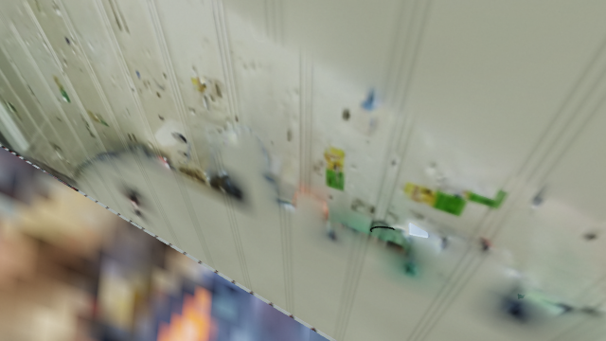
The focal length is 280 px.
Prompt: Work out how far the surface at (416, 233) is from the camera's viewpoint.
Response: 565 mm

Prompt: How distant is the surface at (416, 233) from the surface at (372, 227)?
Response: 92 mm

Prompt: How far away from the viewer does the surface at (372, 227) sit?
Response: 619 mm

